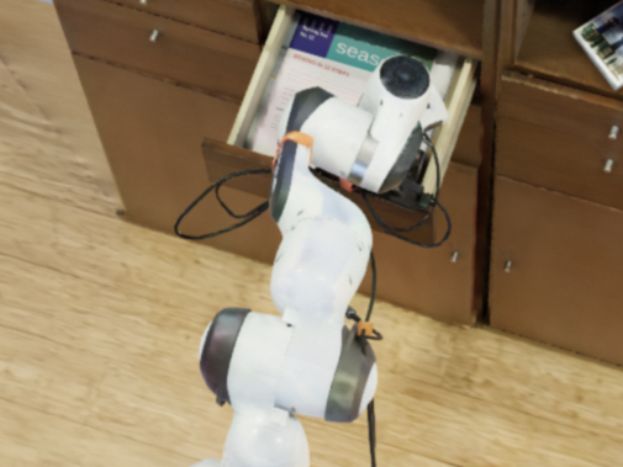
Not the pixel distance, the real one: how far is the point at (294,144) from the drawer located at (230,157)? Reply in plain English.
Just about 0.33 m.

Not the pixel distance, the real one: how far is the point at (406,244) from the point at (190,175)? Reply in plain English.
Just about 0.40 m.

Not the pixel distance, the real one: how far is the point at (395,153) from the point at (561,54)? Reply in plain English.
Just about 0.39 m.

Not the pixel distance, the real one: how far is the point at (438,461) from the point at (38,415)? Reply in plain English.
Just about 0.75 m.

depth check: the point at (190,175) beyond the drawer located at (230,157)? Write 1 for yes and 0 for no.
1

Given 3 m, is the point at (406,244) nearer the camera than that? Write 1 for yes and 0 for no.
0

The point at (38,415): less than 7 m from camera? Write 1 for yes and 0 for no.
1

